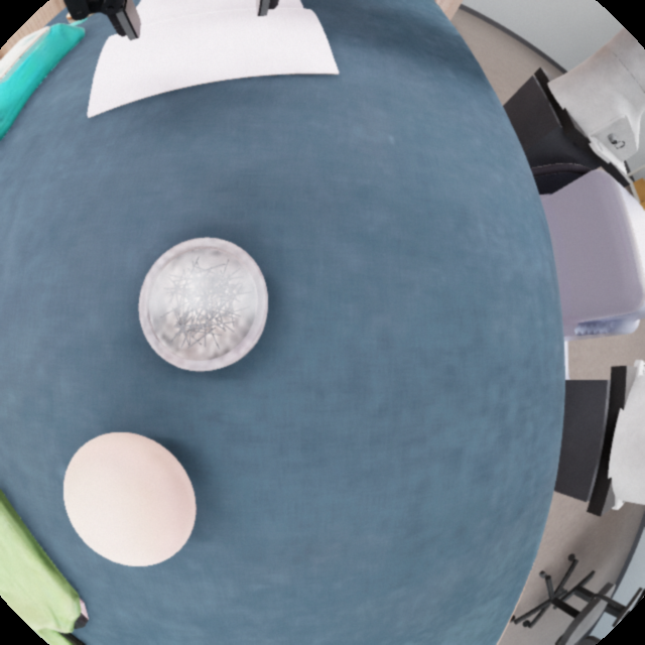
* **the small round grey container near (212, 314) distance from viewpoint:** 0.121m
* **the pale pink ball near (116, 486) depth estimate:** 0.074m
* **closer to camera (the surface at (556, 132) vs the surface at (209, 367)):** the surface at (209, 367)
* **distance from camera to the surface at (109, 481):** 0.074m
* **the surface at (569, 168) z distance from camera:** 0.280m
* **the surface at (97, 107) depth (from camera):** 0.137m
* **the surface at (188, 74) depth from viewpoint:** 0.152m
